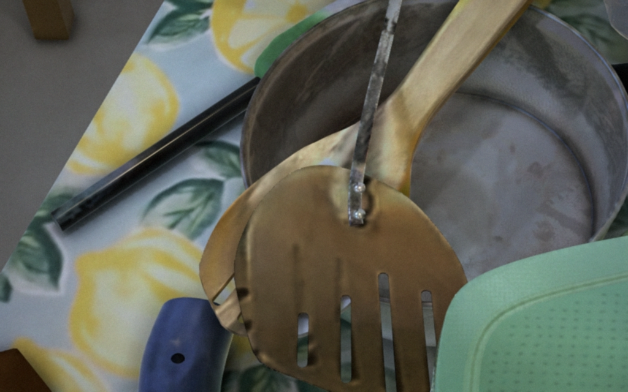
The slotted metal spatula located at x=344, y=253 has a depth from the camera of sixty-four centimetres.
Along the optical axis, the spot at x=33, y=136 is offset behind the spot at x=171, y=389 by one hundred eleven centimetres.
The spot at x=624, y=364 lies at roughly forty-one centimetres from the camera.
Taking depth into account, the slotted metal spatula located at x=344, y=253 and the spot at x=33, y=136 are one hundred fifteen centimetres apart.
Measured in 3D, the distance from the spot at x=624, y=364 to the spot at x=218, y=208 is thirty-four centimetres.
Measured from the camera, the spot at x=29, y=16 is one hundred seventy-eight centimetres away.
